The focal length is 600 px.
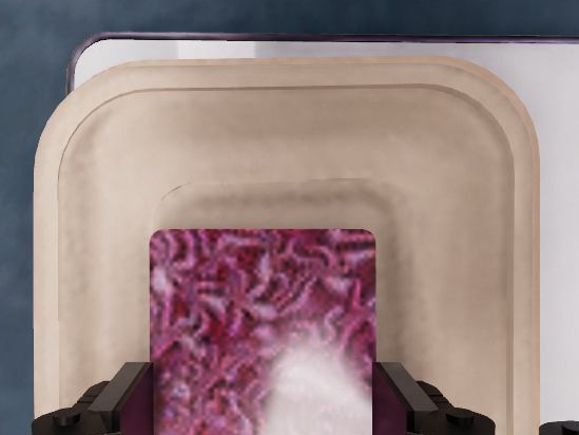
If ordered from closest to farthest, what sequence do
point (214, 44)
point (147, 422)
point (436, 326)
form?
point (147, 422), point (436, 326), point (214, 44)

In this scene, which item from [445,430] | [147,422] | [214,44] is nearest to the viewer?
[445,430]

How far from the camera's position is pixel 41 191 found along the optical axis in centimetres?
15.9

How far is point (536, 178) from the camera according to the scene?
0.548ft

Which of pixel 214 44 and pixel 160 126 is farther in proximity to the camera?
pixel 214 44

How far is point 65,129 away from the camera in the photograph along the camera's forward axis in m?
0.16

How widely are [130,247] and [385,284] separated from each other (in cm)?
6.9

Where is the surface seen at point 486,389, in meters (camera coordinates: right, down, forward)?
(0.053, 0.046, 0.166)

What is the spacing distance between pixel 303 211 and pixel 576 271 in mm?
108

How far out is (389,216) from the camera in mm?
163

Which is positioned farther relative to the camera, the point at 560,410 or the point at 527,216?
the point at 560,410

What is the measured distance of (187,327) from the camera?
15.1 centimetres

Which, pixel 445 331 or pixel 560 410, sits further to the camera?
pixel 560 410

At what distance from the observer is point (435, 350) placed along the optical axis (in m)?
0.16

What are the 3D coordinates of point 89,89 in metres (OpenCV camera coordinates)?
(-0.054, -0.034, 0.158)

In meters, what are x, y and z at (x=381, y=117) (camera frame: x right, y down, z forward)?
(0.024, -0.027, 0.161)

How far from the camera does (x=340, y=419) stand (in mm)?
154

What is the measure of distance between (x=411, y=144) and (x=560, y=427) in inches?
3.06

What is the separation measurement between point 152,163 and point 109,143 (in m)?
0.01

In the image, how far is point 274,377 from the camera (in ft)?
0.51

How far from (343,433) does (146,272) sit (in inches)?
2.58

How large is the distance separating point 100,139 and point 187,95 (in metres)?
0.03

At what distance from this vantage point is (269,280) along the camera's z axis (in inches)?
6.03
